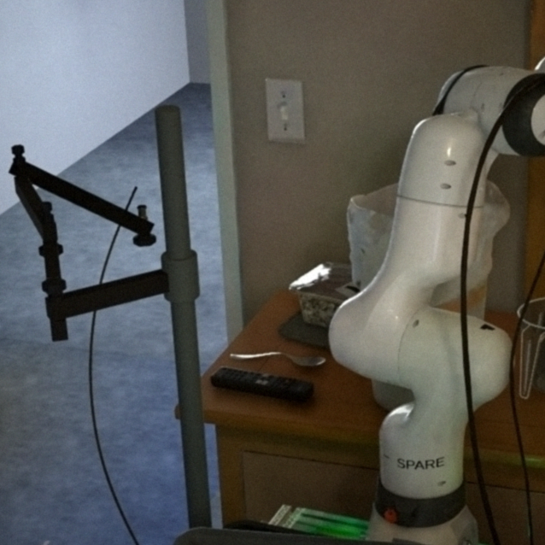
I'd like the distance from the camera to the grey mat at (298,327). Reply in plain English.
=> Somewhere near 2.60 metres.
Report the depth value at the black remote control at (282,390). Reply in plain English.
=> It's about 2.36 metres away.
Give me the range from the camera to the clear plastic food box at (309,300). Reply in plain English.
=> Estimated at 2.58 metres.
Which is at a greater distance from the camera, point (489,235) or point (515,92)? Reply in plain English.
=> Looks like point (489,235).
closer to camera: point (346,462) or point (60,300)? Reply in plain English.
=> I'd say point (60,300).
Is point (540,83) at a shallower depth than point (321,378)?
=> Yes.
Range to the metal spoon at (314,362)? Reply in plain English.
=> Approximately 2.48 metres.
